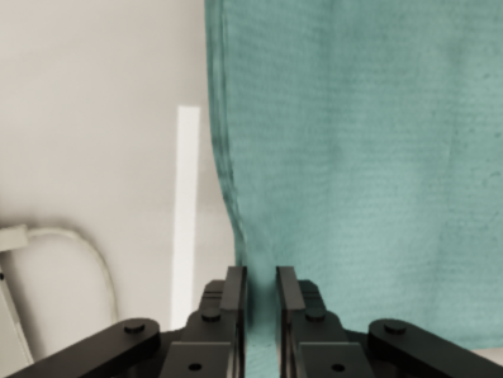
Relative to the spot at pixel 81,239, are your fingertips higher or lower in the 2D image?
lower
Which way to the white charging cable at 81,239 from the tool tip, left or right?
left
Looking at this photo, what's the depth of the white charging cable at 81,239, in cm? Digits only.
24.4
